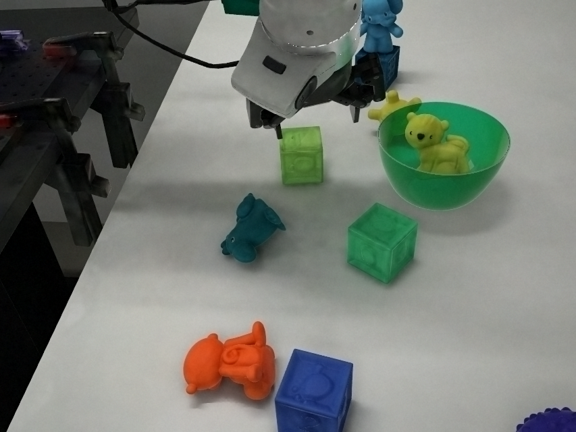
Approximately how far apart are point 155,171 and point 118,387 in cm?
33.9

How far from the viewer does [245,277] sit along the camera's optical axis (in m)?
0.67

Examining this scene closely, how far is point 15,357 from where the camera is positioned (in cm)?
125.6

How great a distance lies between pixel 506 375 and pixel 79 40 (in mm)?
671

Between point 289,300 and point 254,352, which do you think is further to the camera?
point 289,300

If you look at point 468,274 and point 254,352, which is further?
point 468,274

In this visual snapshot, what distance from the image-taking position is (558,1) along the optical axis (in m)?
1.17

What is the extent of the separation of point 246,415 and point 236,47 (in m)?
0.74

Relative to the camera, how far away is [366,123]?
0.89 meters

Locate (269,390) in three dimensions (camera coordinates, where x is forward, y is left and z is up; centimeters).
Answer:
(54.4, 1.7, -15.8)

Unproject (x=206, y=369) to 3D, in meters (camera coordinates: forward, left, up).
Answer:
(0.538, 0.073, -0.138)

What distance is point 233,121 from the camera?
2.977ft

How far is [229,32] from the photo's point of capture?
1141 mm

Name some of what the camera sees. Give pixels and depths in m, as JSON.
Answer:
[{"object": "teal toy", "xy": [257, 213], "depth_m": 0.675}, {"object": "blue block", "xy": [317, 381], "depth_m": 0.501}, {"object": "orange toy", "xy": [226, 360], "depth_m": 0.540}, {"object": "light green block", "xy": [304, 162], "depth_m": 0.761}, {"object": "yellow toy", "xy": [432, 152], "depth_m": 0.747}]

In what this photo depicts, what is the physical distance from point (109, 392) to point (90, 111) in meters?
1.18

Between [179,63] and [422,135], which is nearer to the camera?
[422,135]

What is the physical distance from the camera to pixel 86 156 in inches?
28.79

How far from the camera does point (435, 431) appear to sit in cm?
52.3
